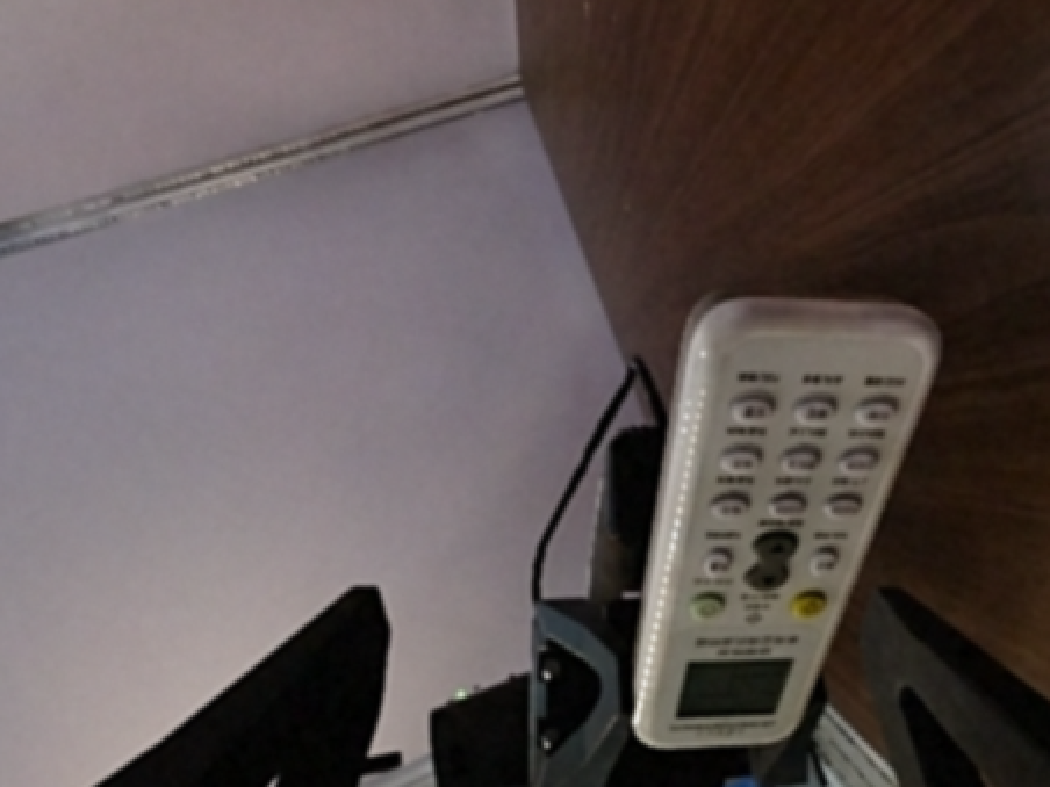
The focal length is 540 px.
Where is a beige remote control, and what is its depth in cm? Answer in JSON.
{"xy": [763, 581], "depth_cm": 12.3}
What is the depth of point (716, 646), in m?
0.134
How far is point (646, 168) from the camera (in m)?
0.370
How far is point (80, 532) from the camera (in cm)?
71.0
